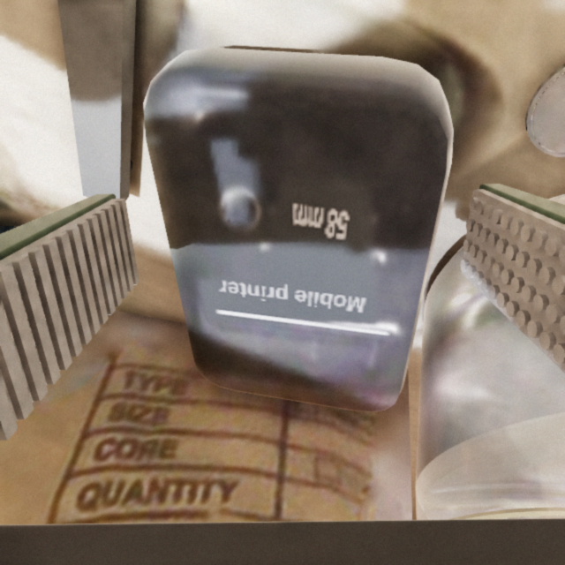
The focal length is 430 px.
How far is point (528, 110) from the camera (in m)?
0.113
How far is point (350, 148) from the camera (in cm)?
9.7
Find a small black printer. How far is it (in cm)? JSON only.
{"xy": [298, 232], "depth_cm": 11.4}
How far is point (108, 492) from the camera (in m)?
0.161
